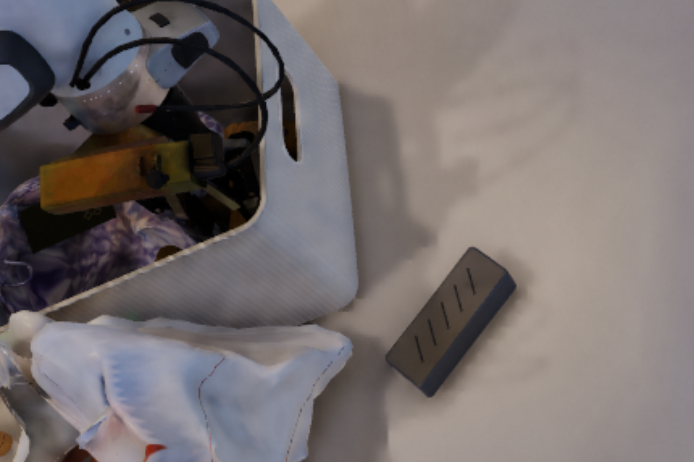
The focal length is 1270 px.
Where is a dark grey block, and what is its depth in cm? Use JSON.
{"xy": [459, 309], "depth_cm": 106.6}
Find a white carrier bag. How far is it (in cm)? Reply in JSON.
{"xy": [209, 403], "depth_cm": 99.5}
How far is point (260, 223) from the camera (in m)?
1.020
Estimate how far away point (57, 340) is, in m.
0.951
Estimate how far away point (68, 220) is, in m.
1.188
